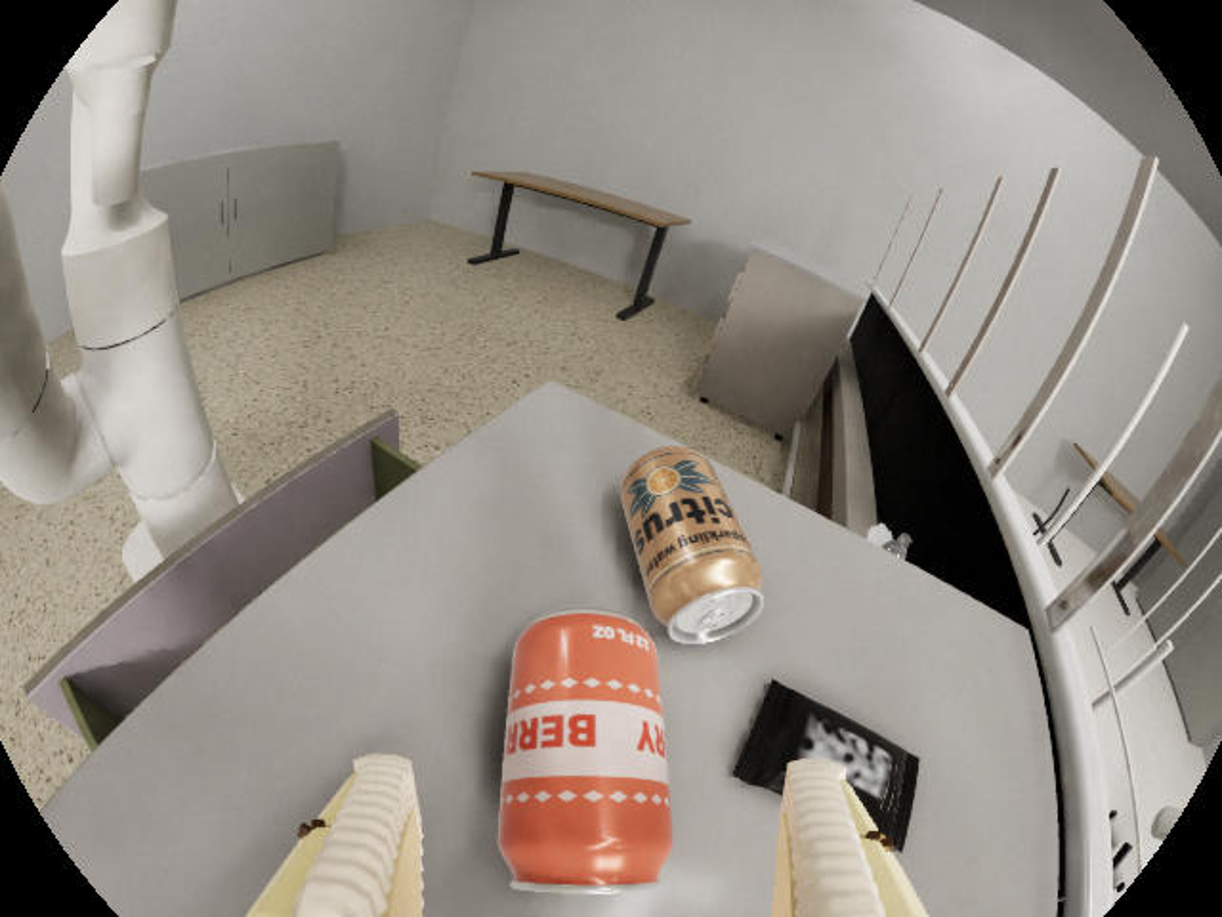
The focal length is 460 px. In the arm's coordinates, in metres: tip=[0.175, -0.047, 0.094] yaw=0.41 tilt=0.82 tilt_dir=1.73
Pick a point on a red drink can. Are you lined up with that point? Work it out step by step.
Red drink can: at (575, 826)
Going straight down, the gripper lands at: (581, 795)
Error right in the image: about -0.001 m
Error up in the image: about -0.010 m
Image right, in the arm's axes = (cos(yaw), sin(yaw)) = (cos(0.41), sin(0.41)) = (0.917, 0.399)
Image up, in the arm's axes = (-sin(yaw), cos(yaw)) = (-0.399, 0.917)
Move = error right * image right + error up * image up = -0.001 * (0.917, 0.399) + (-0.010) * (-0.399, 0.917) = (0.003, -0.010) m
Goal = tip + move = (0.175, -0.047) + (0.003, -0.010) = (0.178, -0.057) m
Distance to move = sqrt(0.003^2 + (-0.010)^2) = 0.010 m
Lined up (within 0.02 m)? 0.010 < 0.02, so yes
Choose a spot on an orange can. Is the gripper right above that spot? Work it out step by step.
Orange can: at (686, 575)
Going straight down, the gripper lands at: (581, 795)
Error right in the image: about 0.052 m
Error up in the image: about 0.112 m
Image right, in the arm's axes = (cos(yaw), sin(yaw)) = (cos(0.41), sin(0.41)) = (0.917, 0.399)
Image up, in the arm's axes = (-sin(yaw), cos(yaw)) = (-0.399, 0.917)
Move = error right * image right + error up * image up = 0.052 * (0.917, 0.399) + 0.112 * (-0.399, 0.917) = (0.003, 0.123) m
Goal = tip + move = (0.175, -0.047) + (0.003, 0.123) = (0.178, 0.076) m
Distance to move = sqrt(0.003^2 + 0.123^2) = 0.123 m
Lined up (within 0.02 m)? 0.123 >= 0.02, so no
